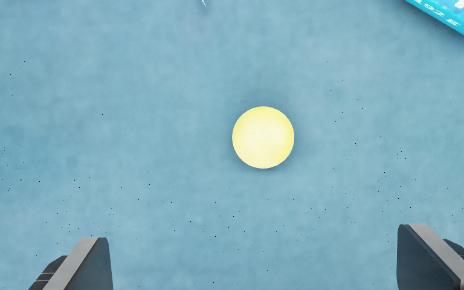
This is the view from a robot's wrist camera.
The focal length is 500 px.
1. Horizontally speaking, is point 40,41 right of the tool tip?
No
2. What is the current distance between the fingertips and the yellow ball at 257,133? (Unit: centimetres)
About 23.7 cm from the yellow ball at 257,133.
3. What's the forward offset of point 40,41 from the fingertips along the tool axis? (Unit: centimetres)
That'd be 30.7 cm.
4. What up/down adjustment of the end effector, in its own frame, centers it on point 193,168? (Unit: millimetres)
You'd move 49 mm down.
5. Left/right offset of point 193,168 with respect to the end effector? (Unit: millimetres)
About 41 mm to the left.
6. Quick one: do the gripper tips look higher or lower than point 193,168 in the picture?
In the picture, the gripper tips appear lower than point 193,168.
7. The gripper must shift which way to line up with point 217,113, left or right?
Left.
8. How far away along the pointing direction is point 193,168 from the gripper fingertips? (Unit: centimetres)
Roughly 28.5 cm ahead of the tips.
